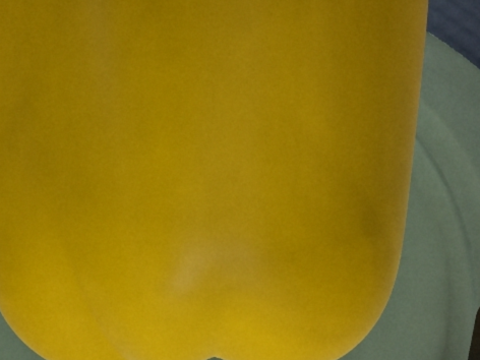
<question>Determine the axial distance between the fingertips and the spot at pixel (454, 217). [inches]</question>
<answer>About 2.0 inches, forward only.</answer>
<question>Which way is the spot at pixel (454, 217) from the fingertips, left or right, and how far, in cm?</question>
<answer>5.7 centimeters to the right, approximately.</answer>
